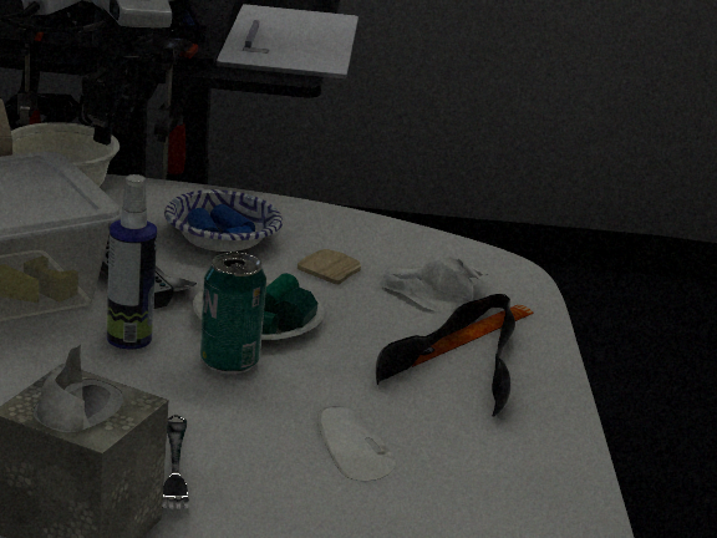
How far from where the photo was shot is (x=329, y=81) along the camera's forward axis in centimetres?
361.5

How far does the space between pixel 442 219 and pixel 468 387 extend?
2.10m

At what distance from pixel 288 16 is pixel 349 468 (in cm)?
103.7

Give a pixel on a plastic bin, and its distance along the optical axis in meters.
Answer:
(8, 292), 1.674 meters

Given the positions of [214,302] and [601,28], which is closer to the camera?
[214,302]

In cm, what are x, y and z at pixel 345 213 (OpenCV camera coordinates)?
(-1.8, -7.6, 206.6)

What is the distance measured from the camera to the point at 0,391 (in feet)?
5.12

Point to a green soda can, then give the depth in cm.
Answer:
(222, 313), 160.0 cm

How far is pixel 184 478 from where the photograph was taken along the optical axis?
4.762ft

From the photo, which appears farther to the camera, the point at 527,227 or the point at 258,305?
the point at 527,227

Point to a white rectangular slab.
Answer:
(259, 26)

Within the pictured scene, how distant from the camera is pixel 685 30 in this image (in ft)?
11.58

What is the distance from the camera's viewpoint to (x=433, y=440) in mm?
1560

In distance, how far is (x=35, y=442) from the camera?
50.14 inches

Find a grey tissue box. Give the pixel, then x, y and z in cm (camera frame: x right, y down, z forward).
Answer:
(76,443), at (-23.4, 14.5, 125.4)

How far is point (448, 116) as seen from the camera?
364.2 centimetres

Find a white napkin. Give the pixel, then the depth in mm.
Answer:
(453, 277), 1851 mm

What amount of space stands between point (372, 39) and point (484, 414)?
2.07 metres

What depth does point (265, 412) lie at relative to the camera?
62.03 inches

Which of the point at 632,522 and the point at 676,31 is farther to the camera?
the point at 676,31

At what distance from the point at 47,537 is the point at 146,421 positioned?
132 mm

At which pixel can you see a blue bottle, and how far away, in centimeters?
[136, 310], 164.5 centimeters

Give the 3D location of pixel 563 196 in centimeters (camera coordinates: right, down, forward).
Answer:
(50.6, -18.0, 372.0)
